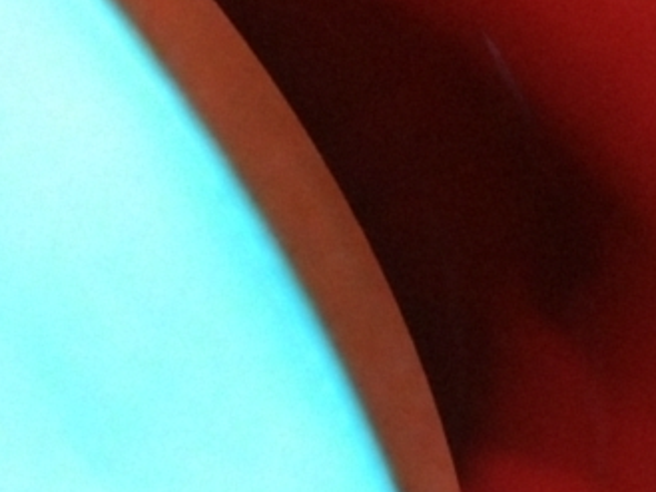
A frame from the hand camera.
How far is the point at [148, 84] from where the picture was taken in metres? 0.066 m.
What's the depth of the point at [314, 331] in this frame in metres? 0.067 m.
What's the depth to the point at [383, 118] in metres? 0.108 m.
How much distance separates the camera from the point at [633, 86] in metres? 0.090 m.
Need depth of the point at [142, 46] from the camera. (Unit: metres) 0.065 m.
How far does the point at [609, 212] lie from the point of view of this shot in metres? 0.096 m.
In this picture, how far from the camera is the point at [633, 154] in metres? 0.093 m.
